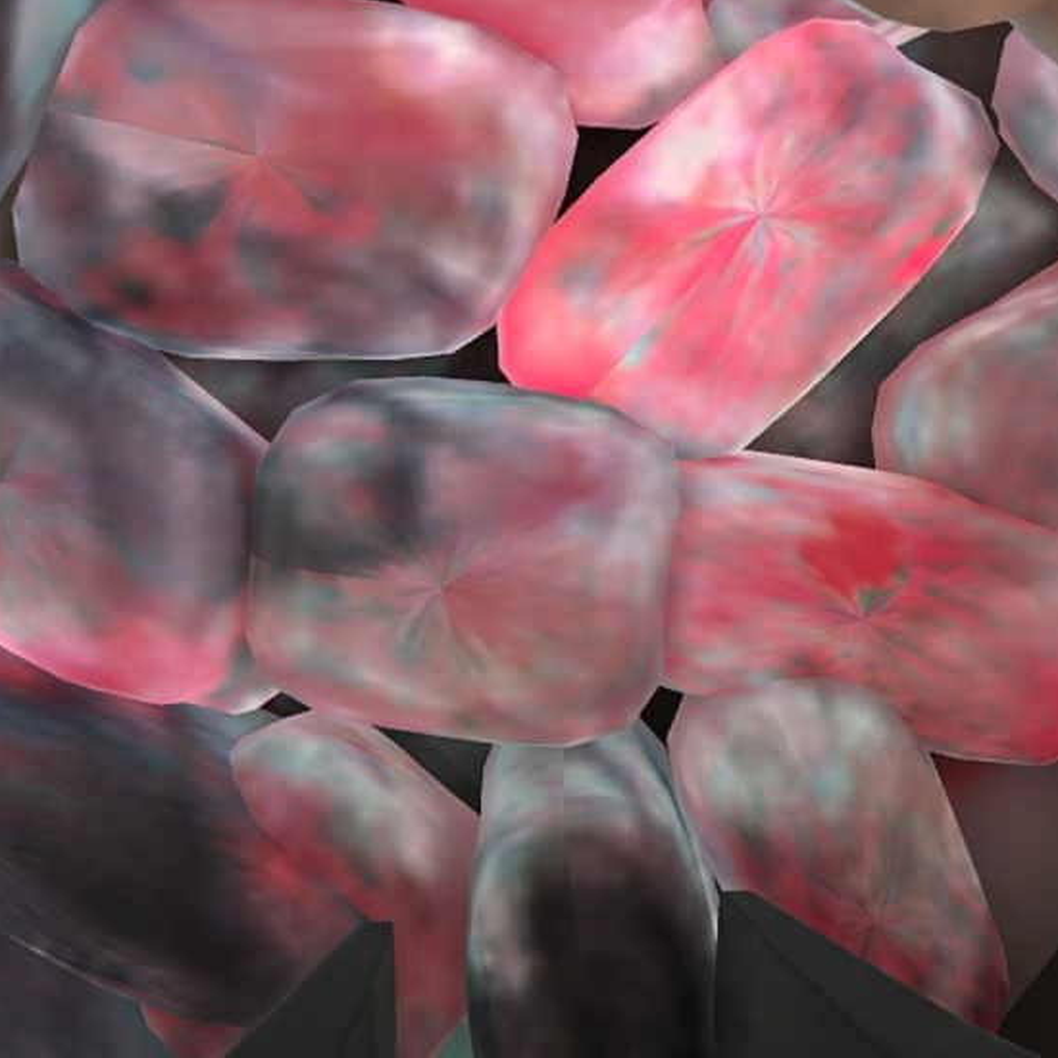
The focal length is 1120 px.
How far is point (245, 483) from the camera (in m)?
0.124
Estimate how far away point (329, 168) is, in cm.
12.0
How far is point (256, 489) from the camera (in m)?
0.121
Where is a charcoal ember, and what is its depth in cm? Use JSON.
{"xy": [831, 168], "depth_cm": 11.9}
